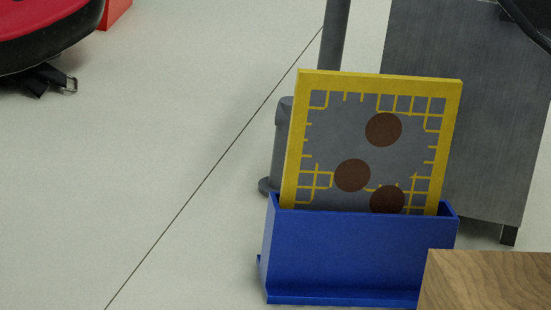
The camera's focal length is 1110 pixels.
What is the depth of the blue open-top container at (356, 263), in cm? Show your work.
Real size ≈ 5.8 cm
Edges: (354, 306), (359, 212)
Size in pixels = √((359 - 354)² + (306 - 212)²) = 94 px
Depth = focal length × real size / size in pixels = 1110 × 5.8 / 94 = 68.5 cm
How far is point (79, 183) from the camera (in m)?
0.773
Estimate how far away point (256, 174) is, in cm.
82.4
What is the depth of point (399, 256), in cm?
66.9
